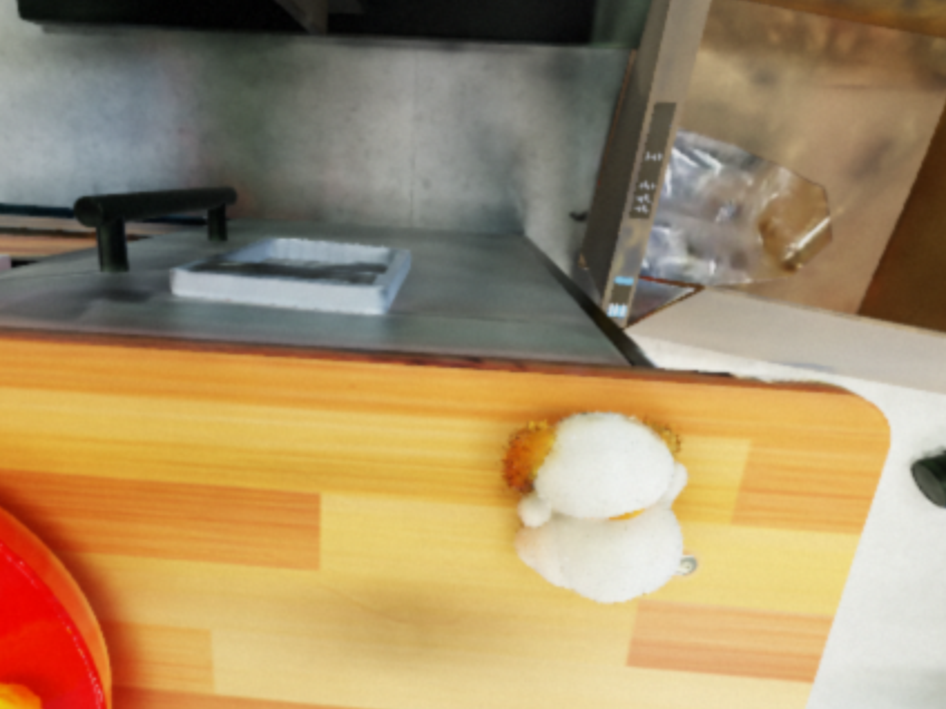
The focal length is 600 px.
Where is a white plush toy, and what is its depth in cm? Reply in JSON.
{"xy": [610, 498], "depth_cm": 15.2}
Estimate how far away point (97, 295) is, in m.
0.294
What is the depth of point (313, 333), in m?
0.256
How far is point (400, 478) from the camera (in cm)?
19.5
